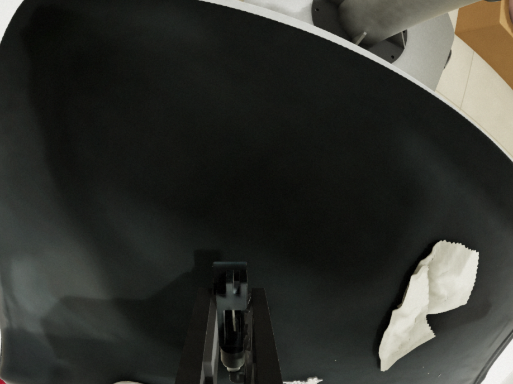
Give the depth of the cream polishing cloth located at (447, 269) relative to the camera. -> 16.0cm
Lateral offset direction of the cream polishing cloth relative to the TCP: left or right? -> right
